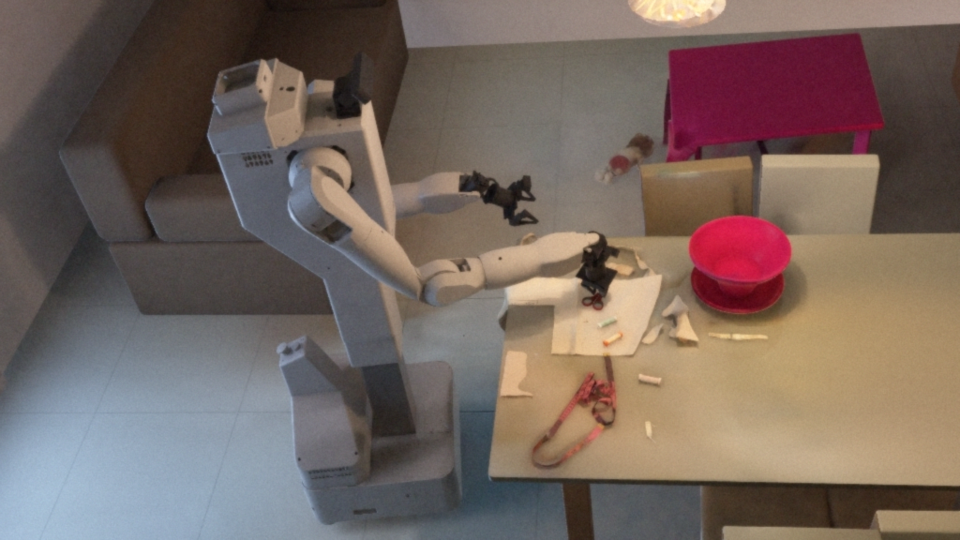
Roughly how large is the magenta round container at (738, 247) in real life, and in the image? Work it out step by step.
Real size ~ 24.7 cm
Edges: (694, 264), (787, 264)
Size in the image = 787 - 694 = 93 px
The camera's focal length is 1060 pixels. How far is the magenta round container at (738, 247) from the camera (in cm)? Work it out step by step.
Depth = focal length * real size / size in the image = 1060 * 24.7 / 93 = 281.5 cm
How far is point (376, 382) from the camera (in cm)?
331.6
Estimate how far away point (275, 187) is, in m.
2.73
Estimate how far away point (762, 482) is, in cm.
257.1
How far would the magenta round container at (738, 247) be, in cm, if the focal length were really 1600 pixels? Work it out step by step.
Depth = focal length * real size / size in the image = 1600 * 24.7 / 93 = 424.9 cm
